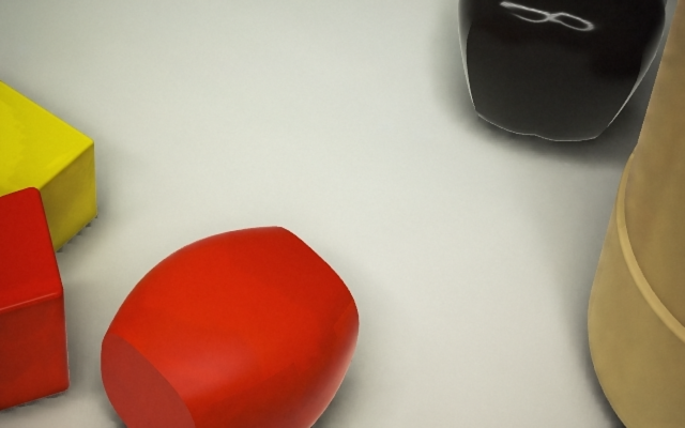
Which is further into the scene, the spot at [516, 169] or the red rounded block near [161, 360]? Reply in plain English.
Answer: In terms of distance to the camera, between the spot at [516, 169] and the red rounded block near [161, 360] the larger belongs to the spot at [516, 169].
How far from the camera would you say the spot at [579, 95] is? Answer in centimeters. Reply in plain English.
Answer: The spot at [579, 95] has a depth from the camera of 48.3 cm.
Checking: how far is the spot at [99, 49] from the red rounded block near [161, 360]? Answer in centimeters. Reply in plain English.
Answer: A straight line from the spot at [99, 49] to the red rounded block near [161, 360] would be 13.8 cm long.
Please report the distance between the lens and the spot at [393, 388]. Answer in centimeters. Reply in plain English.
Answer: The depth of the spot at [393, 388] is 45.7 cm.
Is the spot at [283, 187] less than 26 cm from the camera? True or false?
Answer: False.
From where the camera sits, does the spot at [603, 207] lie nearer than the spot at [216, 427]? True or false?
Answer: False.
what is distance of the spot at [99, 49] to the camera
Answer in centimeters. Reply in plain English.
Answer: The depth at the spot at [99, 49] is 52.1 cm.
